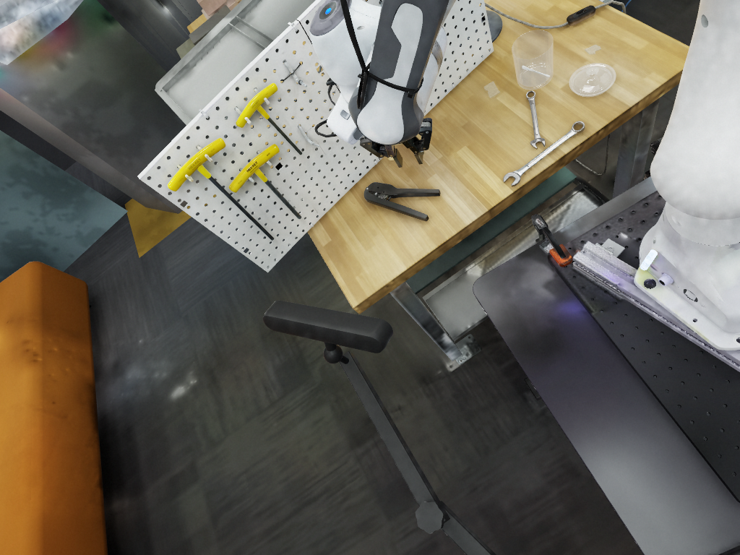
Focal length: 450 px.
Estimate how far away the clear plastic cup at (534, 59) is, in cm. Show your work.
Real size ≈ 8.7 cm
Edge pixels: (513, 59), (553, 59)
Apparent size = 553 - 513 = 40 px
Depth = focal length · real size / apparent size = 450 · 8.7 / 40 = 97.9 cm
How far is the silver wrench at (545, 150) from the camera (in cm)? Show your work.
Real size ≈ 18.7 cm
Edge pixels: (513, 177), (582, 122)
Apparent size = √((582 - 513)² + (177 - 122)²) = 88 px
Depth = focal length · real size / apparent size = 450 · 18.7 / 88 = 95.6 cm
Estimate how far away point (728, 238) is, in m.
0.548
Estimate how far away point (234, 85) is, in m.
0.820
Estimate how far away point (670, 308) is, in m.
0.674
